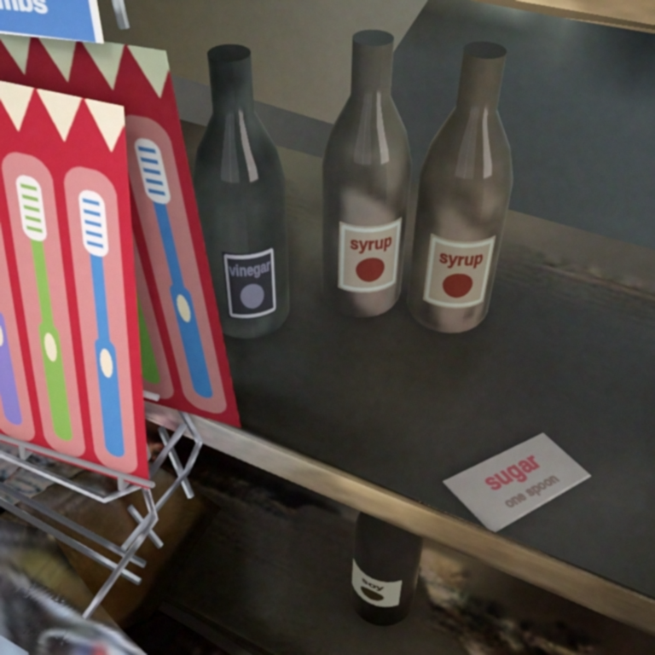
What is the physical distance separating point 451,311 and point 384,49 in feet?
0.583

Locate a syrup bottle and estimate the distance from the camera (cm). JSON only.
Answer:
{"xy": [376, 166], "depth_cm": 47.4}

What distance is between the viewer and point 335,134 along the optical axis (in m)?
0.478

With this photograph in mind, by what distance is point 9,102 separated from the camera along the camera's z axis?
33.3cm

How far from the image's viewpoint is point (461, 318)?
20.95 inches

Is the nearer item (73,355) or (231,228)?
(73,355)

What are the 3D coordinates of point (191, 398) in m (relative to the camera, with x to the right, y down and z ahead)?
(-0.077, 0.040, 0.442)

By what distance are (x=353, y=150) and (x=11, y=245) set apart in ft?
0.672

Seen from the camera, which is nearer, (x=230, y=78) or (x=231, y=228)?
(x=230, y=78)

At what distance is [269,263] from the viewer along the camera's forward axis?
1.632ft

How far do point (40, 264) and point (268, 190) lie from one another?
148 mm

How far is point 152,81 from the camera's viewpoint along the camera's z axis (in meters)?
0.328

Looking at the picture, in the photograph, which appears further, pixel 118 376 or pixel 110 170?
pixel 118 376

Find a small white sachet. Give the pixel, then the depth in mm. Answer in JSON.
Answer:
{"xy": [485, 491], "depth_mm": 441}

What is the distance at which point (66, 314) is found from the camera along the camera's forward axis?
0.381 m

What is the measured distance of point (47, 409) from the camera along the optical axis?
1.371ft

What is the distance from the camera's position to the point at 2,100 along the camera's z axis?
334 mm

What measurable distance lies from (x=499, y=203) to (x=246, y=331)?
18.6 centimetres

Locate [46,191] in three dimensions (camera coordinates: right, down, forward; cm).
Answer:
(-12.6, -6.1, 35.0)
